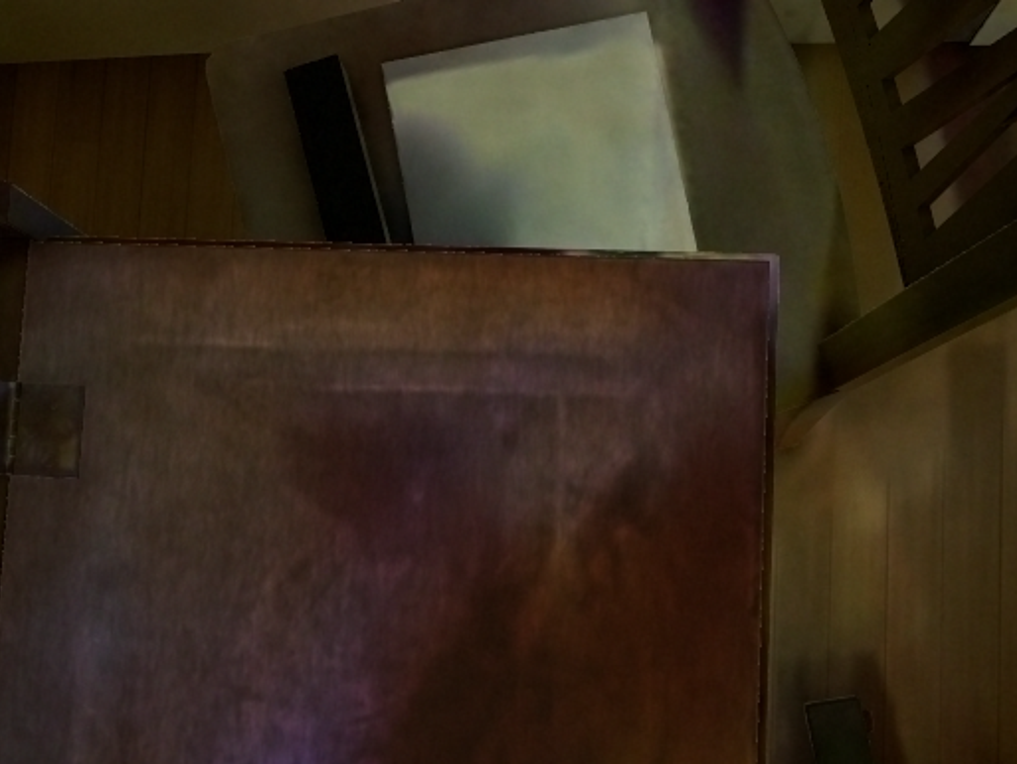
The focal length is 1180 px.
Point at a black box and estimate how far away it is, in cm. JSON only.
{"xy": [361, 206], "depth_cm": 85.0}
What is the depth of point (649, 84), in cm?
86.3
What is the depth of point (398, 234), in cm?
88.0
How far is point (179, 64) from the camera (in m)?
1.404
